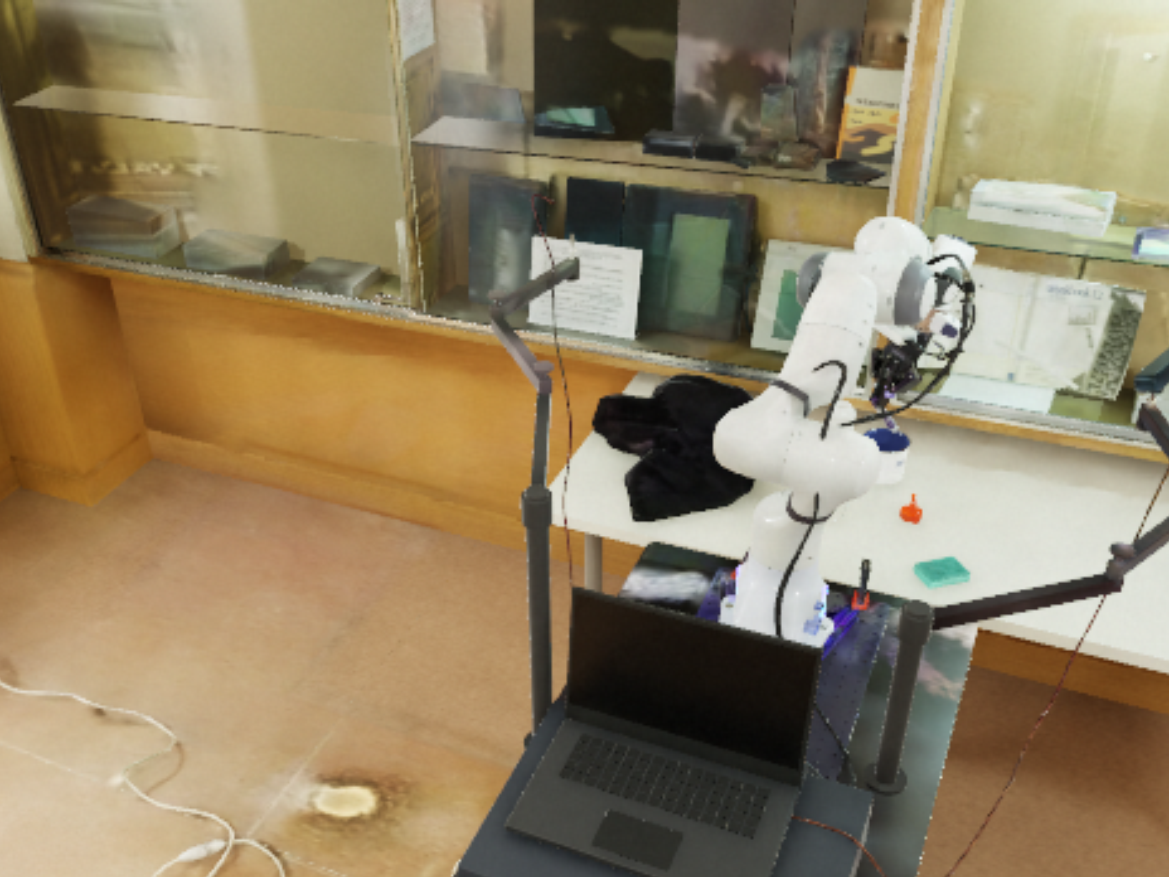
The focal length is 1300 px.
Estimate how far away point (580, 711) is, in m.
1.94
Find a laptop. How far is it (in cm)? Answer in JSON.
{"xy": [709, 795], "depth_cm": 182.2}
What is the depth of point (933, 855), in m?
2.87
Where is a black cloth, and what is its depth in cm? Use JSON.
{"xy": [686, 417], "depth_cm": 278.3}
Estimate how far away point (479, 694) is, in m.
3.43
